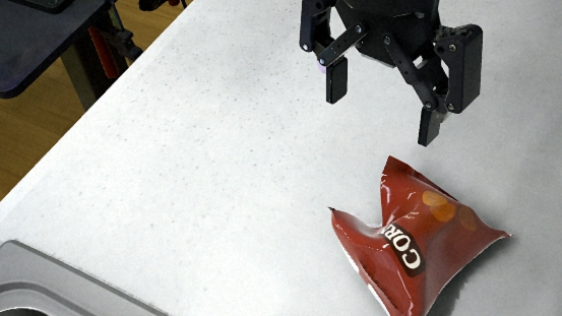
Q1. Tell me the depth offset from the red chip bag near (411, 234) to the spot at (11, 170).
A1. Looks like 132.2 cm.

Q2. Tell me the depth offset from the spot at (235, 123) to the spot at (85, 86).
A2. Looks like 43.1 cm.

Q3. Tell me the depth offset from the spot at (101, 201) to the spot at (18, 111).
A3. Looks like 133.2 cm.

Q4. How far is the red chip bag near (411, 234) located from the spot at (11, 170)?
A4. 158.4 cm or so.

Q5. Tell me how far it is between the spot at (205, 77) and the spot at (235, 123).
A5. Straight line: 8.6 cm.

Q6. Can you tell how far the spot at (205, 77) is from the camera?
A6. Approximately 79.5 cm.

